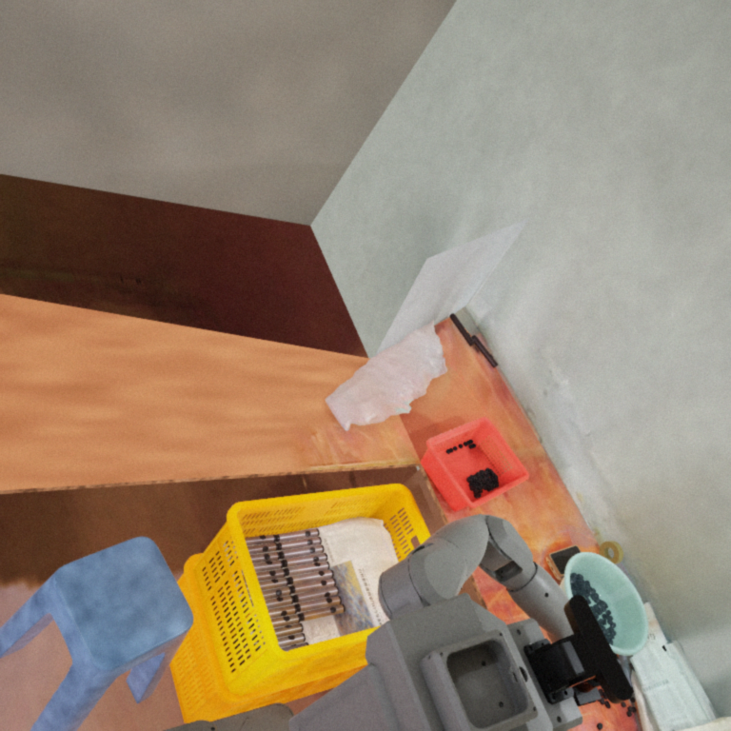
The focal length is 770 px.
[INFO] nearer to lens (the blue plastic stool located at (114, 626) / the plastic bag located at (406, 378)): the blue plastic stool
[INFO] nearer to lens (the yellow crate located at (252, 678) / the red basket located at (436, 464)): the yellow crate
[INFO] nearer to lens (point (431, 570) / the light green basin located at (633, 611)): point (431, 570)
